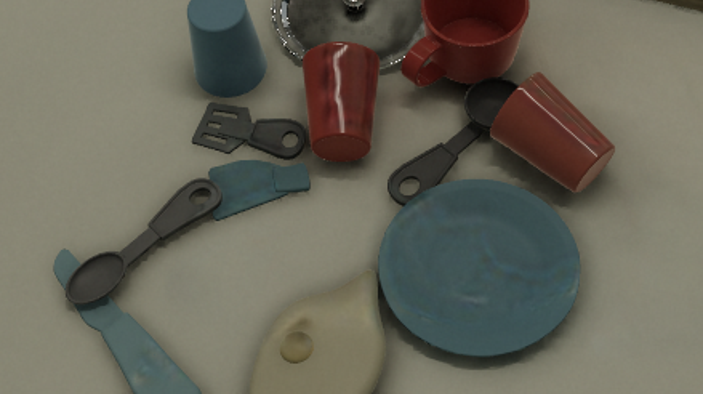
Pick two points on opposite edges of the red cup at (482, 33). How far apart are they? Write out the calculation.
True size ~ 5.5 cm
Edge pixels: (421, 15), (518, 44)
Size in pixels = sqrt((518 - 421)**2 + (44 - 15)**2) = 101 px
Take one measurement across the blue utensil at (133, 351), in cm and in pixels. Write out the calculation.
True size ~ 2.1 cm
Edge pixels: (118, 366), (151, 336)
Size in pixels = sqrt((151 - 118)**2 + (366 - 336)**2) = 45 px
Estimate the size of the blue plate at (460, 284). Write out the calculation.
True size ~ 9.9 cm
Edge pixels: (377, 268), (579, 268)
Size in pixels = 579 - 377 = 202 px
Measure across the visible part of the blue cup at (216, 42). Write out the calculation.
True size ~ 3.8 cm
Edge pixels: (190, 46), (259, 37)
Size in pixels = sqrt((259 - 190)**2 + (46 - 37)**2) = 70 px
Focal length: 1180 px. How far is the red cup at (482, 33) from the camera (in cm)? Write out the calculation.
Distance = focal length * true size / size in pixels = 1180 * 5.5 / 101 = 64.3 cm
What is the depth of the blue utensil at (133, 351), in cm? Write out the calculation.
Distance = focal length * true size / size in pixels = 1180 * 2.1 / 45 = 55.1 cm
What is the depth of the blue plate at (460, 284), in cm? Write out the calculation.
Distance = focal length * true size / size in pixels = 1180 * 9.9 / 202 = 57.8 cm
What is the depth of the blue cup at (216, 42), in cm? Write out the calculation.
Distance = focal length * true size / size in pixels = 1180 * 3.8 / 70 = 64.1 cm
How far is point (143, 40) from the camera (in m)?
0.693
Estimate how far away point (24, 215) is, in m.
0.634
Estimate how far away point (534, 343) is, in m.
0.560
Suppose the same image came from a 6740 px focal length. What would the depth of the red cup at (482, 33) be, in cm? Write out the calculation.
Distance = focal length * true size / size in pixels = 6740 * 5.5 / 101 = 367.0 cm
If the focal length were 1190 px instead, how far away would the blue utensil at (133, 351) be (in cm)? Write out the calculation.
Distance = focal length * true size / size in pixels = 1190 * 2.1 / 45 = 55.5 cm
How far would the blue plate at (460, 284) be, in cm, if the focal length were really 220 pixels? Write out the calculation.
Distance = focal length * true size / size in pixels = 220 * 9.9 / 202 = 10.8 cm
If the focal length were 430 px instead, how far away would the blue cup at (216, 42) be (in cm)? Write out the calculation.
Distance = focal length * true size / size in pixels = 430 * 3.8 / 70 = 23.3 cm
